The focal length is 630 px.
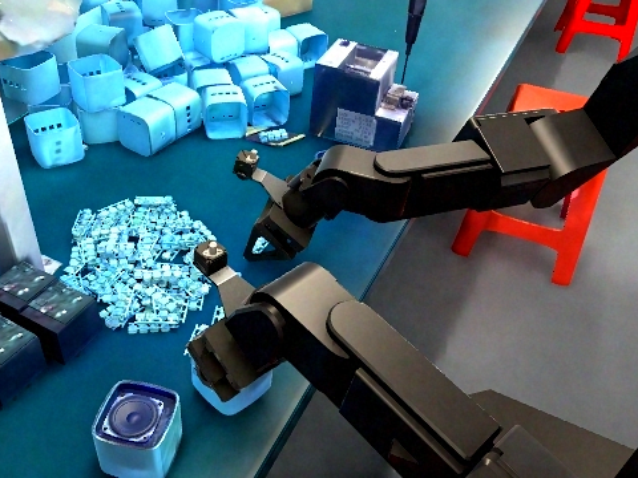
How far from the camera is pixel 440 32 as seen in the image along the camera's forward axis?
1.623 metres

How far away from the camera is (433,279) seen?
6.374 feet

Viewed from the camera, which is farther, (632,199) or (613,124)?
(632,199)

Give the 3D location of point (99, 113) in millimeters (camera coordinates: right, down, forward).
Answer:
(-377, -216, 1055)

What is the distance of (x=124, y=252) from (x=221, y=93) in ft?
1.362

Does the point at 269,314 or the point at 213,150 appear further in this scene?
the point at 213,150

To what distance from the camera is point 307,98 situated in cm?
128.5

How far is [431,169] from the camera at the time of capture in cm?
74.2

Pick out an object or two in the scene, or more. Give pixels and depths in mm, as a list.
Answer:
- red stool [573, 243]: 1892 mm
- blue speaker box [122, 425]: 608 mm
- screw feeder [348, 93]: 1092 mm

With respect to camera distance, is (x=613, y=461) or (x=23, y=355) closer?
(x=23, y=355)

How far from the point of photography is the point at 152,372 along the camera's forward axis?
2.388 ft

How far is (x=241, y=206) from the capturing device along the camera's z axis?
98.8cm

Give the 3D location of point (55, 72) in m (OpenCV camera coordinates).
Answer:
(-0.456, -0.288, 1.060)

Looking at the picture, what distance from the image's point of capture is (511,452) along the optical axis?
42.3 cm

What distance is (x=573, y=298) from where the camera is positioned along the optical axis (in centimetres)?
193.8

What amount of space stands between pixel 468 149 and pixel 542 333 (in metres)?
1.186

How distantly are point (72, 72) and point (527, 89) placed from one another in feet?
4.606

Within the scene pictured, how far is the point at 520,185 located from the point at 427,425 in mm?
432
